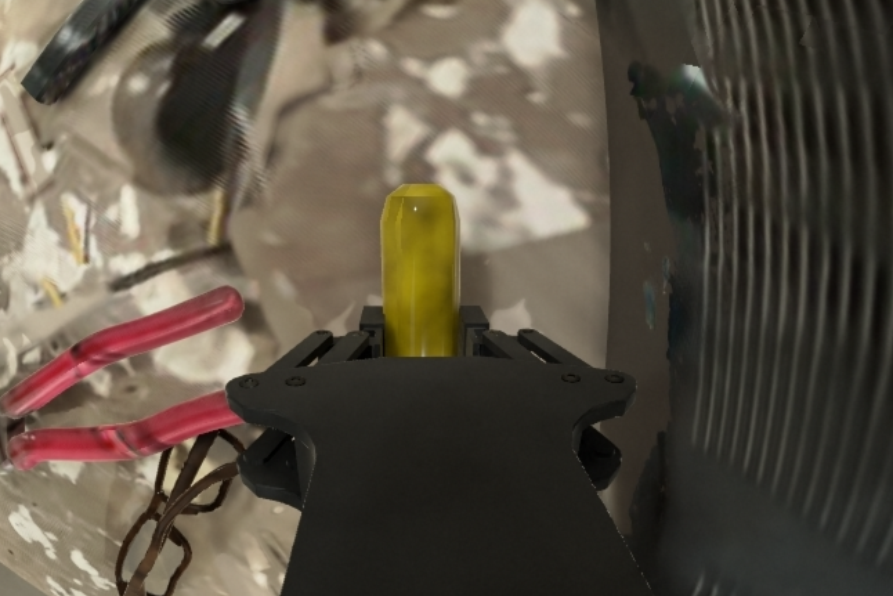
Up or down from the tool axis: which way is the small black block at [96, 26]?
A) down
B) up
B
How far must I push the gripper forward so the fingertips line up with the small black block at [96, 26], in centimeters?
1.3 centimeters
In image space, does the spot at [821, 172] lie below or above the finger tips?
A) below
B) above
B
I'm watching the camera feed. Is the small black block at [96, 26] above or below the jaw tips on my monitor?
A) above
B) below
A
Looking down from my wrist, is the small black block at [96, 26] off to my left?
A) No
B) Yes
B
